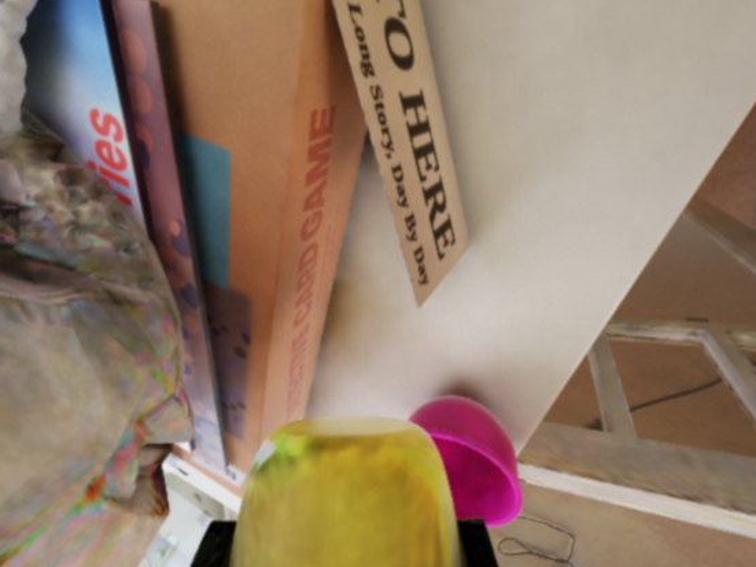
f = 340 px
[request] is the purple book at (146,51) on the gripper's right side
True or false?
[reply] False.
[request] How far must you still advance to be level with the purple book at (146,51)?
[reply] 40 millimeters.
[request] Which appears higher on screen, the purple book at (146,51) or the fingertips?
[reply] The purple book at (146,51).
